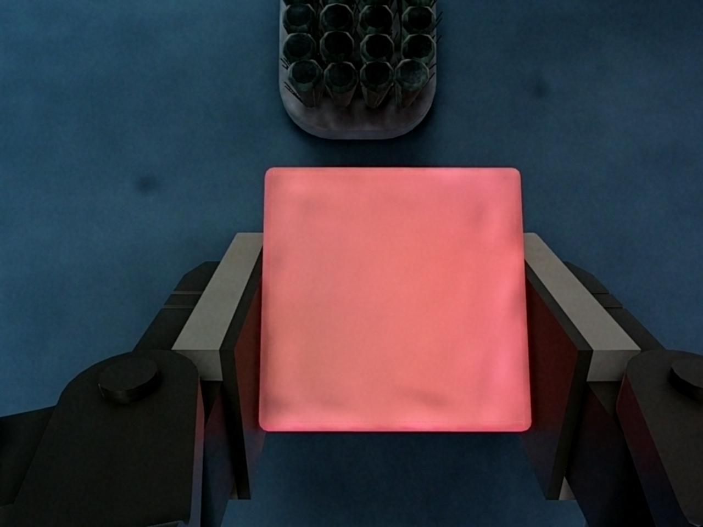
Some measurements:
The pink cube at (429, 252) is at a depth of 7.1 cm.
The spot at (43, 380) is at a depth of 12.5 cm.
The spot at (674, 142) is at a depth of 13.0 cm.
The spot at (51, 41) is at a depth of 13.4 cm.
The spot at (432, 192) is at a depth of 7.2 cm.
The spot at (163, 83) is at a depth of 13.3 cm.
